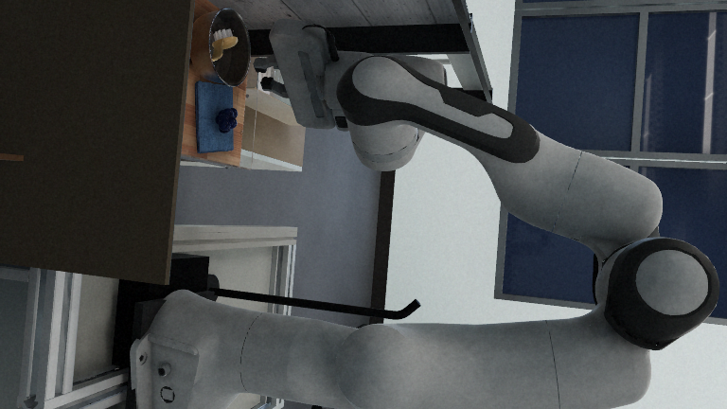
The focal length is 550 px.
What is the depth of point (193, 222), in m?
1.72
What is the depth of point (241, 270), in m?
1.10
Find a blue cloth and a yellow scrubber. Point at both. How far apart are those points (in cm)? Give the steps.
Blue cloth: pixel (211, 98), depth ≈ 86.2 cm
Yellow scrubber: pixel (221, 44), depth ≈ 83.9 cm
Gap in the image plane ≈ 8.2 cm
Depth gap = 86.2 − 83.9 = 2.3 cm
Total distance = √(gap in the image plane² + depth gap²) = √(8.2² + 2.3²) = 8.5 cm
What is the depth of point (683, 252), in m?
0.56
